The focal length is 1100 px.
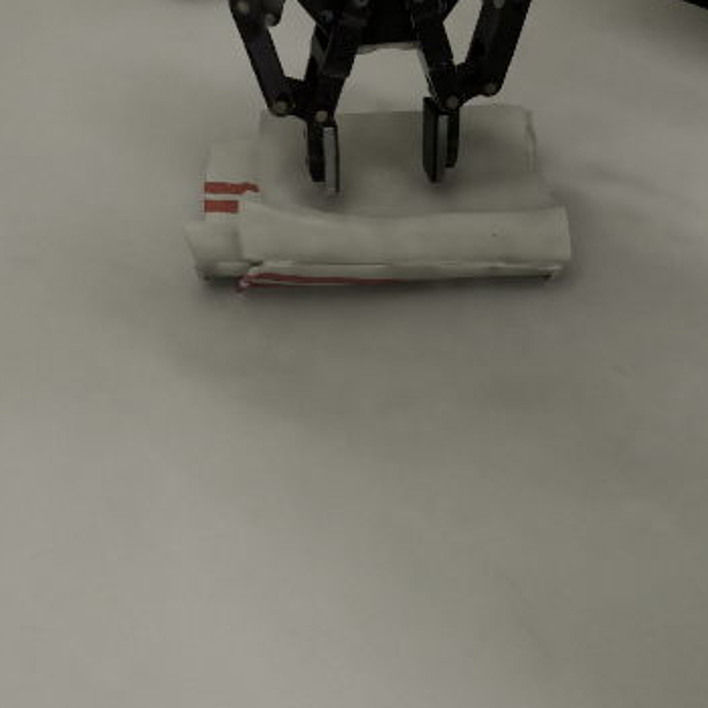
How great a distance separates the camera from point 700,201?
55.9 centimetres

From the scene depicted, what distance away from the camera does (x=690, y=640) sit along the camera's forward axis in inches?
13.51

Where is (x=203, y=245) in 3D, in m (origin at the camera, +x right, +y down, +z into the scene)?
(-0.066, -0.047, 0.482)

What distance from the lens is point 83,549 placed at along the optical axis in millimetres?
385

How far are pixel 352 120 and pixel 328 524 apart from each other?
0.278 metres

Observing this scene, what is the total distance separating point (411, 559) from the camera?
1.230 feet

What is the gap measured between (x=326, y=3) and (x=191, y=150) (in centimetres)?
17.1

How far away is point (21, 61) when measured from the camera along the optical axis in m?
0.731

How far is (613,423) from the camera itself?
0.426 m

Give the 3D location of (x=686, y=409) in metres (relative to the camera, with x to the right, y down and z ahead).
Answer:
(0.132, 0.022, 0.431)

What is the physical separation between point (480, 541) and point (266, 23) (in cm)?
24.1

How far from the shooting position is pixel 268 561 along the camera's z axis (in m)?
0.377

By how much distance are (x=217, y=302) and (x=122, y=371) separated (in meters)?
0.060

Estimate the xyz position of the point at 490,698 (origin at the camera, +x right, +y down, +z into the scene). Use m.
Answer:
(0.042, 0.105, 0.329)

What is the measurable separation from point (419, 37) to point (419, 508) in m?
0.215

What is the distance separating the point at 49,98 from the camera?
684 mm

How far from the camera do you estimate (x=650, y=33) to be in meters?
0.734
